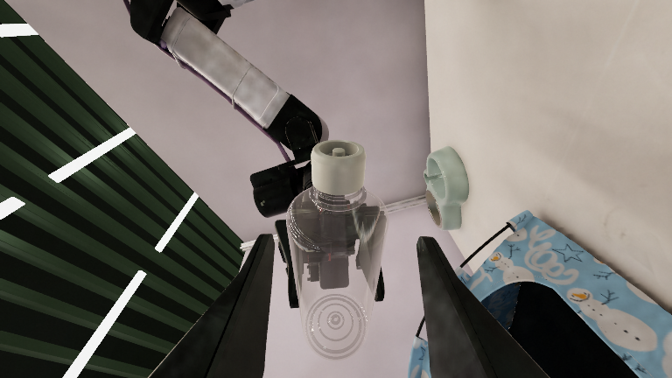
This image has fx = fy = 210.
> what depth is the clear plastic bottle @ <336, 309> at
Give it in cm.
12.5 cm.
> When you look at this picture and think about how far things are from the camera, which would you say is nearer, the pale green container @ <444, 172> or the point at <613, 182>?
The point at <613, 182> is closest.
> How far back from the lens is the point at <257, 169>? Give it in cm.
Its depth is about 82.3 cm.
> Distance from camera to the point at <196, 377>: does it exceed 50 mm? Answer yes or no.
Yes
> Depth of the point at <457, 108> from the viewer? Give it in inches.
Close to 18.9 in.
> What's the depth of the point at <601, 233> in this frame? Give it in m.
It's about 0.243 m away.
